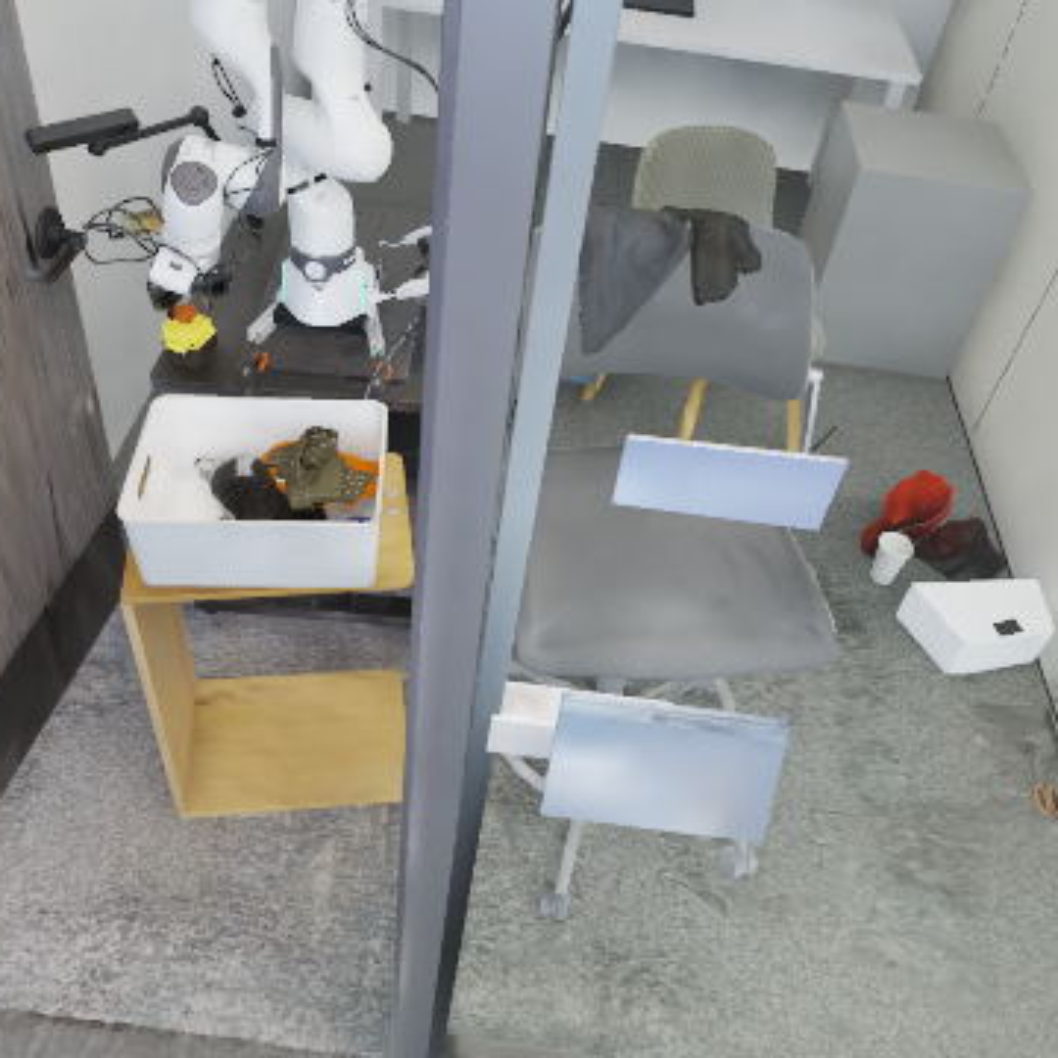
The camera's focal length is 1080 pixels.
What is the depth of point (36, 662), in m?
2.142
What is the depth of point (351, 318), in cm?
200.7
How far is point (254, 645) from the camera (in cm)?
245.2
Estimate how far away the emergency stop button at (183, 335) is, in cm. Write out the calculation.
Real size ≈ 10.3 cm
Edge pixels: (164, 320), (211, 358)
Apparent size = √((211 - 164)² + (358 - 320)²) = 60 px
Depth = focal length · real size / apparent size = 1080 · 10.3 / 60 = 185.4 cm
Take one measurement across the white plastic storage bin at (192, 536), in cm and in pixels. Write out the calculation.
Real size ≈ 32.7 cm
Edge pixels: (249, 587), (254, 396)
Apparent size = √((254 - 249)² + (587 - 396)²) = 191 px
